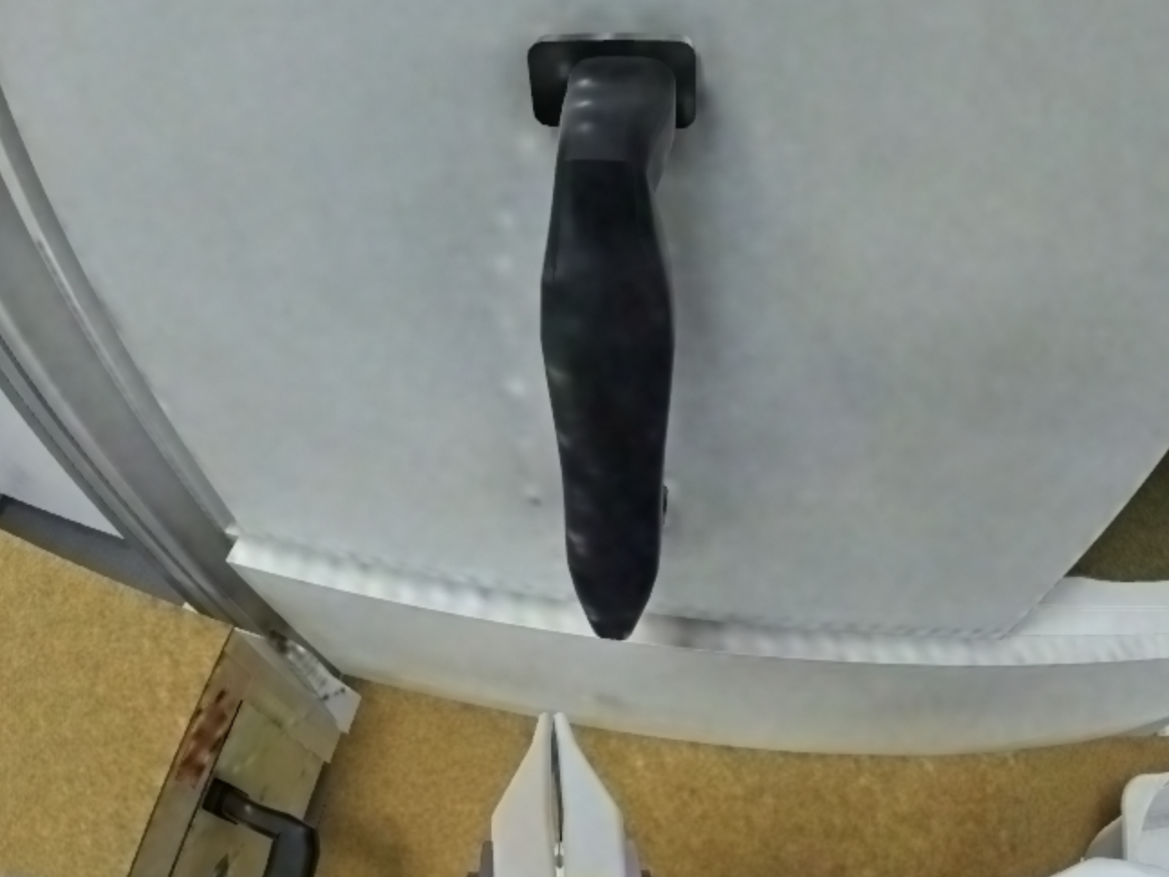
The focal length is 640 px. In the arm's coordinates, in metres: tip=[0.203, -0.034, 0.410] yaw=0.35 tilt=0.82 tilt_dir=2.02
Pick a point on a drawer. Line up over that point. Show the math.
Drawer: pixel (264, 843)
Going straight down, the gripper lands at: (591, 851)
Error right in the picture: about -0.258 m
Error up in the picture: about -0.018 m
Picture right, in the arm's axes = (cos(yaw), sin(yaw)) = (cos(0.35), sin(0.35)) = (0.939, 0.343)
Picture up, in the arm's axes = (-sin(yaw), cos(yaw)) = (-0.343, 0.939)
Move = error right * picture right + error up * picture up = -0.258 * (0.939, 0.343) + (-0.018) * (-0.343, 0.939) = (-0.236, -0.105) m
New position = tip + move = (0.203, -0.034) + (-0.236, -0.105) = (-0.033, -0.139) m
Distance to move = sqrt((-0.236)^2 + (-0.105)^2) = 0.258 m
Already lined up (within 0.02 m)? 0.258 >= 0.02, so no
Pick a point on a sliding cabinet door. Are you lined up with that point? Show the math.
Sliding cabinet door: pixel (414, 94)
Going straight down, the gripper lands at: (591, 851)
Error right in the picture: about -0.026 m
Error up in the picture: about 0.128 m
Picture right, in the arm's axes = (cos(yaw), sin(yaw)) = (cos(0.35), sin(0.35)) = (0.939, 0.343)
Picture up, in the arm's axes = (-sin(yaw), cos(yaw)) = (-0.343, 0.939)
Move = error right * picture right + error up * picture up = -0.026 * (0.939, 0.343) + 0.128 * (-0.343, 0.939) = (-0.068, 0.111) m
New position = tip + move = (0.203, -0.034) + (-0.068, 0.111) = (0.135, 0.077) m
Distance to move = sqrt((-0.068)^2 + 0.111^2) = 0.130 m
Lined up (within 0.02 m)? 0.130 >= 0.02, so no
